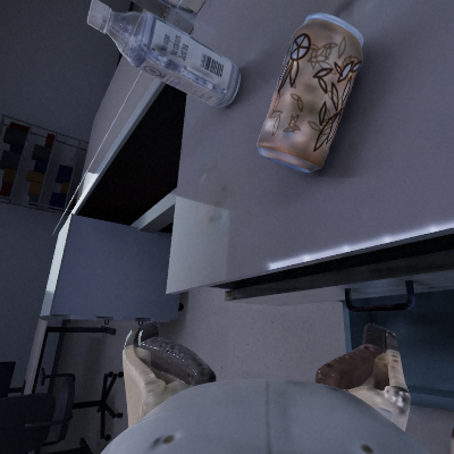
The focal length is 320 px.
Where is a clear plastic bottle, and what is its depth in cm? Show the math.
Location: (144, 41)
Edges: (159, 79), (182, 31)
Apparent size = √((182 − 159)² + (79 − 31)²) = 53 px
True size ≈ 6.8 cm
Depth = focal length × true size / apparent size = 320 × 6.8 / 53 = 41.1 cm
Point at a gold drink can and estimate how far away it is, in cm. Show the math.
Location: (311, 101)
Edges: (283, 165), (338, 18)
Apparent size = √((338 − 283)² + (165 − 18)²) = 157 px
True size ≈ 12.0 cm
Depth = focal length × true size / apparent size = 320 × 12.0 / 157 = 24.5 cm
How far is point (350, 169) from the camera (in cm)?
26.7
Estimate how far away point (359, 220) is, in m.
0.249
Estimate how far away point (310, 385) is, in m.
0.092
